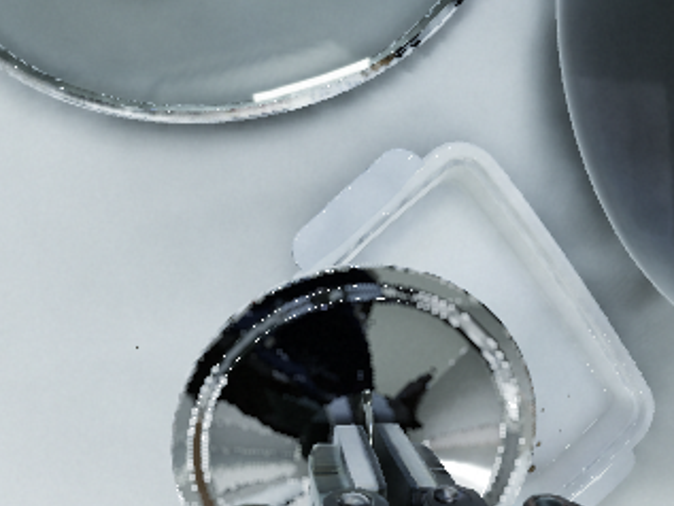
The camera is separated from the point at x=413, y=353 by 163 mm.
The camera is separated from the point at x=396, y=109 by 243 mm.
The camera is separated from the point at x=585, y=111 by 211 mm.
The camera is separated from the point at x=322, y=305 by 159 mm.
